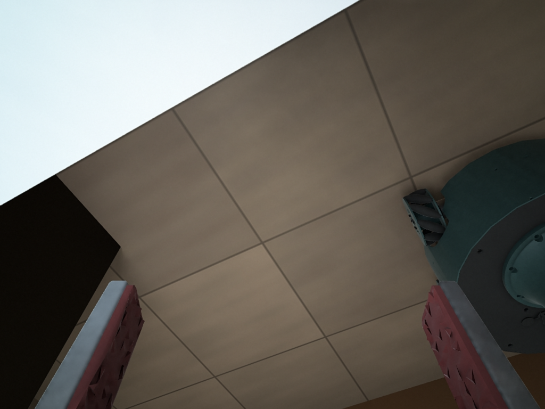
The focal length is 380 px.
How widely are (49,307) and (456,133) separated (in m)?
1.028

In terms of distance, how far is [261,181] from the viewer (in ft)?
3.353

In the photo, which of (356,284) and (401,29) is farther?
(356,284)

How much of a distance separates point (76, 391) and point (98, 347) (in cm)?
1.2

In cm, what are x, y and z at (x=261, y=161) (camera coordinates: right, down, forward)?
(-3.0, -11.1, 99.3)

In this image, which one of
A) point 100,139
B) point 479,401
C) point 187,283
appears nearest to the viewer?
point 479,401

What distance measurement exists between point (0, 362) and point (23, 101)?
72.4 centimetres

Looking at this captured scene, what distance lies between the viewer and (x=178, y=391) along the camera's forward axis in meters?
1.468

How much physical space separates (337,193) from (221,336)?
2.160ft

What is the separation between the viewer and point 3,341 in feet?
2.324

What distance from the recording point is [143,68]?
6.26 inches

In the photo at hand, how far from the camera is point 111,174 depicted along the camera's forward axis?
3.317 ft

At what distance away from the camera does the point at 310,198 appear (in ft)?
3.439

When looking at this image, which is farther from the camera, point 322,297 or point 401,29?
point 322,297

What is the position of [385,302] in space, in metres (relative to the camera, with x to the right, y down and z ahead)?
(0.364, 0.318, 1.240)

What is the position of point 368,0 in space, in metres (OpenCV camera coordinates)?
(0.203, -0.430, 0.810)

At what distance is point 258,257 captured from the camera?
114.8 centimetres

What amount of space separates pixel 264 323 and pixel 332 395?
1.548 ft

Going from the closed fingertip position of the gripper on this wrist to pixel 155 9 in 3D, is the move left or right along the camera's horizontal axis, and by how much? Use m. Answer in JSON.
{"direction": "left", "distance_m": 0.048}

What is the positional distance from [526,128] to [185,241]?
3.109 ft

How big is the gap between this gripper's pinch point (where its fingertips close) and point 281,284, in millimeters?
1106

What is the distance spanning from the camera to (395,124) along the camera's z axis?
3.097ft

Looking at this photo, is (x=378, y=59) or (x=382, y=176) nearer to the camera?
(x=378, y=59)

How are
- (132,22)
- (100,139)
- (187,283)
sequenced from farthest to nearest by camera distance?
(187,283)
(100,139)
(132,22)

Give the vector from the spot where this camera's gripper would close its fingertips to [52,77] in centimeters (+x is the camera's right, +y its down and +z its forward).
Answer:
(-9.6, -8.4, 4.3)

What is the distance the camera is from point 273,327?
1296 mm

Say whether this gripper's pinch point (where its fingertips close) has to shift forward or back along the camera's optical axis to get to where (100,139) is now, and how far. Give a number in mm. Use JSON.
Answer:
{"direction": "forward", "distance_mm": 57}
